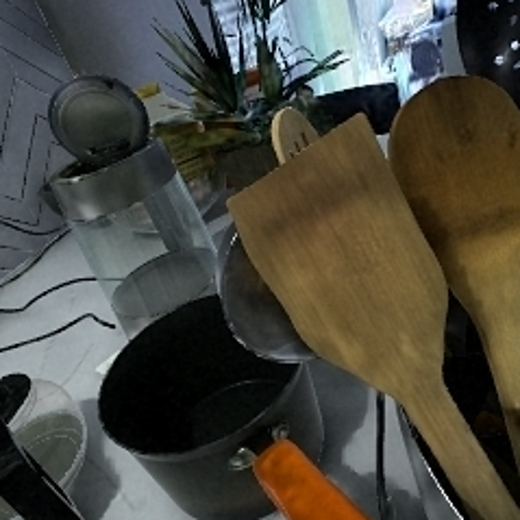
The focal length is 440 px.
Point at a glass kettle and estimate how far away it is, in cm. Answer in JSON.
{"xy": [116, 216], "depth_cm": 44.6}
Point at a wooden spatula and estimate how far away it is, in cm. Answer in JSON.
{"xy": [299, 236], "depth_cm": 15.5}
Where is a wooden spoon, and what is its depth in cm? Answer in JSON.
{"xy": [486, 201], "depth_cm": 18.6}
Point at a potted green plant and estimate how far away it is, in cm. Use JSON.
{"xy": [216, 72], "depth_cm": 72.1}
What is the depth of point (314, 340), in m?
0.168
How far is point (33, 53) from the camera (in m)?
1.004
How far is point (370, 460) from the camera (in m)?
0.354
